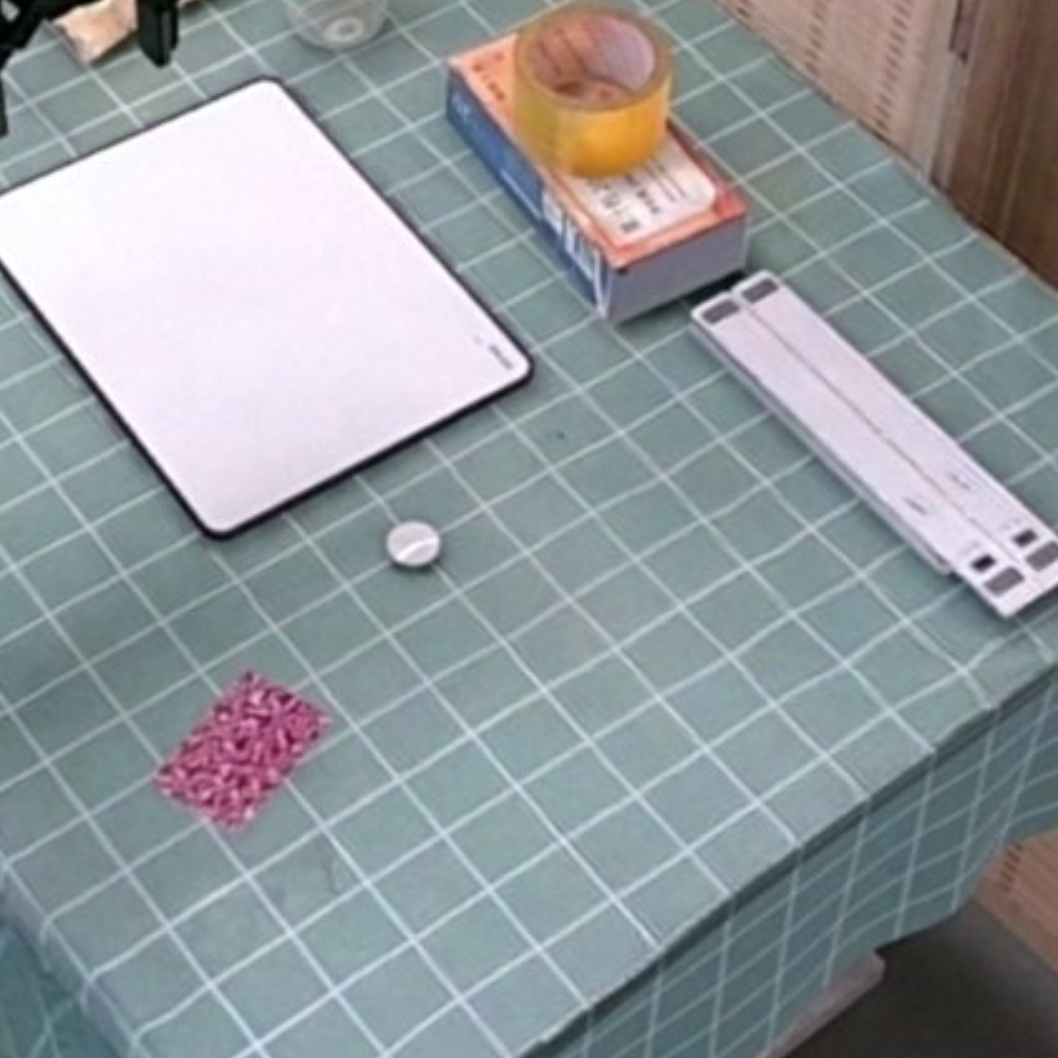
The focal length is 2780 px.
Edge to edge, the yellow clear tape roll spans 0.09 m.
